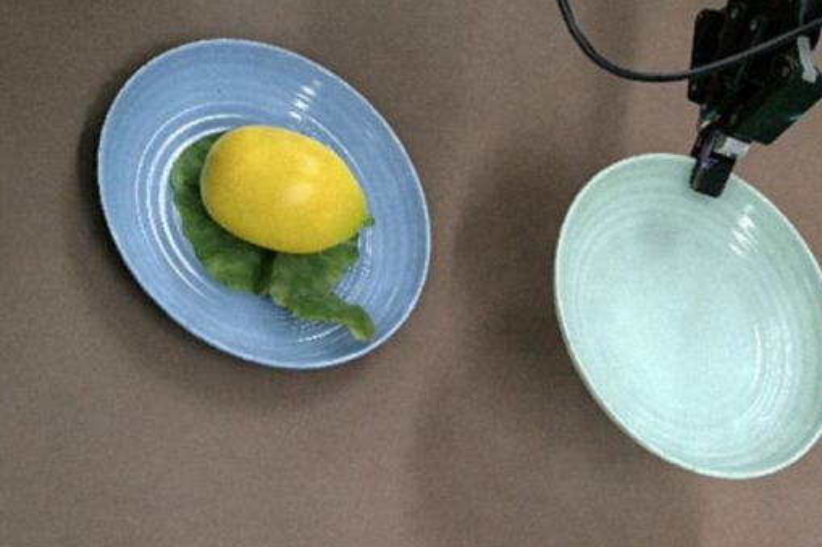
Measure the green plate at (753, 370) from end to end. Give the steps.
Actual size ≈ 19.8 cm
Opposite edges: (619, 161), (774, 470)
Size in pixels = √((774 - 619)² + (470 - 161)²) = 346 px
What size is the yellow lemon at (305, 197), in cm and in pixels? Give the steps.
Actual size ≈ 9.7 cm
Opposite edges: (205, 164), (374, 220)
Size in pixels = √((374 - 205)² + (220 - 164)²) = 178 px
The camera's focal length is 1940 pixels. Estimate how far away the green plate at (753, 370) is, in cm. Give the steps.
Depth = focal length · actual size / size in pixels = 1940 · 19.8 / 346 = 111.0 cm
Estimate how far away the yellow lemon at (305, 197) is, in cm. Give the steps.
Depth = focal length · actual size / size in pixels = 1940 · 9.7 / 178 = 105.7 cm
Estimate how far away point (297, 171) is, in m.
1.039
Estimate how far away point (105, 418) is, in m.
1.012
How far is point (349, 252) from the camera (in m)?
1.117
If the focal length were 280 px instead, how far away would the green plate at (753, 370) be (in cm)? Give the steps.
Depth = focal length · actual size / size in pixels = 280 · 19.8 / 346 = 16.0 cm
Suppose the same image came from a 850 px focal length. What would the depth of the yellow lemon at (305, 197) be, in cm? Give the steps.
Depth = focal length · actual size / size in pixels = 850 · 9.7 / 178 = 46.3 cm
